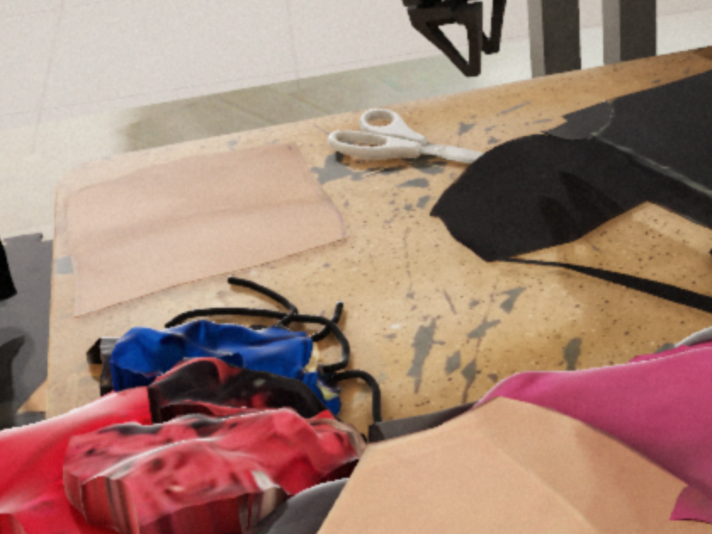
Is pixel (610, 369) further away from the camera than pixel (194, 193)?
=> No
Say how far pixel (610, 369) is from pixel (352, 289). A rough figure will do.
=> About 0.3 m
does the camera sit more than 0.9 m from pixel (685, 218)
=> Yes
